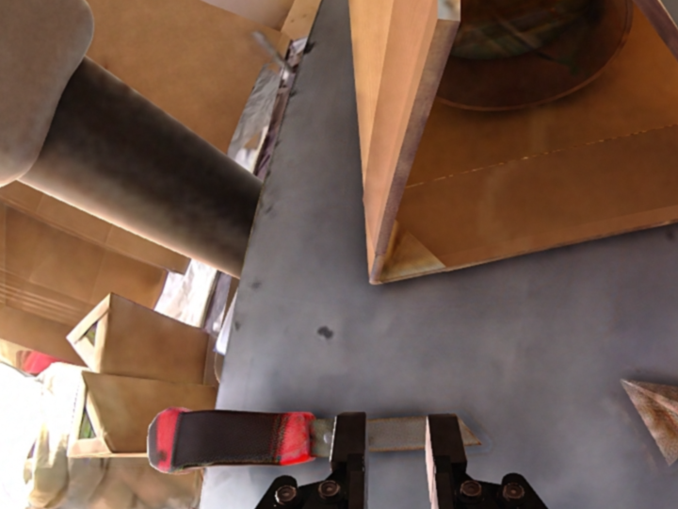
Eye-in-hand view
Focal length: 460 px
In this camera frame, the fingers aim at the brown cardboard box near (498,94) once they move up.
Projected onto the approach axis, the distance from the fingertips to the brown cardboard box near (498,94) comes to 165 millimetres.
In the plane at right angles to the fingers, the tool must move to align with the surface at (561,149) by 91 millimetres right and 57 millimetres up.
